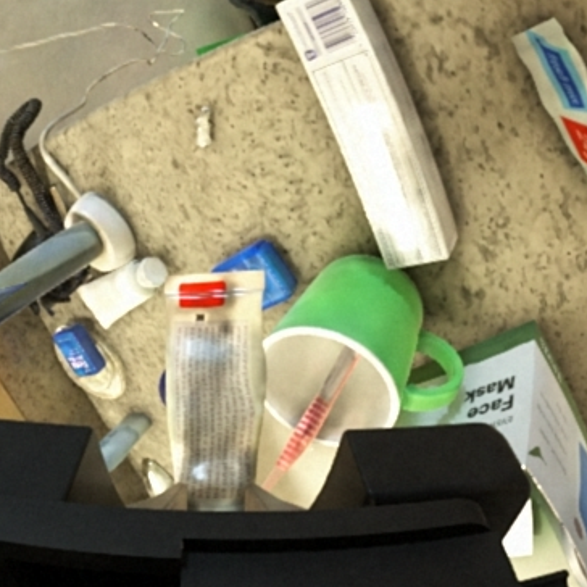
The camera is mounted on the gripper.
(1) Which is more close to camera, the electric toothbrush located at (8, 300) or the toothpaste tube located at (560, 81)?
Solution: The toothpaste tube is the nearer one.
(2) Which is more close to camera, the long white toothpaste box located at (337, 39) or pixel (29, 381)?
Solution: The long white toothpaste box located at (337, 39) is the nearer one.
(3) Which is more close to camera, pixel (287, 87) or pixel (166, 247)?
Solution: Pixel (287, 87) is the nearer one.
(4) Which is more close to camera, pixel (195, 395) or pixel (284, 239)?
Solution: Pixel (195, 395) is the nearer one.
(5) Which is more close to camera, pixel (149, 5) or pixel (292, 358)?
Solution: Pixel (292, 358) is the nearer one.
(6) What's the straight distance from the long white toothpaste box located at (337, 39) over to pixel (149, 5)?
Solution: It's about 0.645 m.
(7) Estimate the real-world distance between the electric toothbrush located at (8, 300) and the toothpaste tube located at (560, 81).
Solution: 0.320 m or so.
